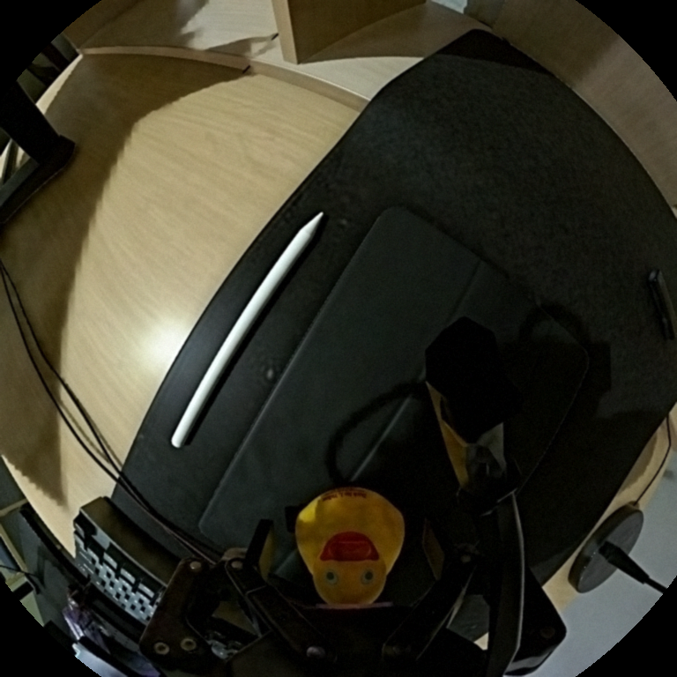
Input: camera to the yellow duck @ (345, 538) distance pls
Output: 9.7 centimetres
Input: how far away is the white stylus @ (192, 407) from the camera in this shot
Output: 15.6 centimetres
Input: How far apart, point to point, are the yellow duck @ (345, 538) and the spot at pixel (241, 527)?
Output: 9.6 centimetres
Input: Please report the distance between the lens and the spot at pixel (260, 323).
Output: 16.5 centimetres
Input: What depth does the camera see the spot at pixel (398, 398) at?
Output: 14.9 centimetres
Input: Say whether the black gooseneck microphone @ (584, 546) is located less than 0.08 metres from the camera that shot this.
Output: no
